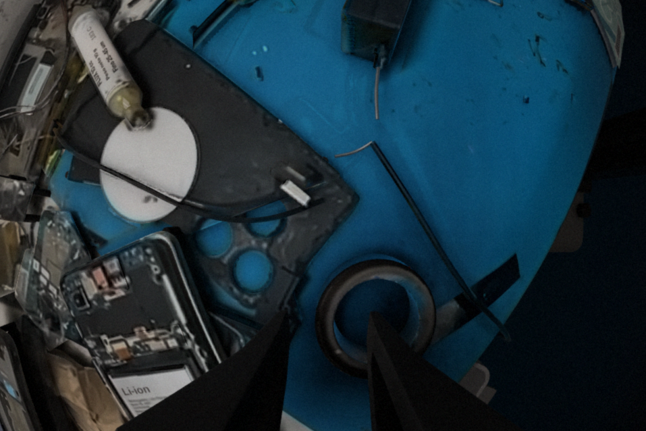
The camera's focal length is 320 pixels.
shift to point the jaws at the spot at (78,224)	14.4 centimetres left, 1.7 centimetres up.
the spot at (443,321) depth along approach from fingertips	2.4 centimetres.
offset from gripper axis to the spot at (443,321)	5.6 centimetres right, 2.1 centimetres down.
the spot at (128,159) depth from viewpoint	13.6 centimetres.
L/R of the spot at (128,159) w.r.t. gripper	Left.
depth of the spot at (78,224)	15.2 centimetres.
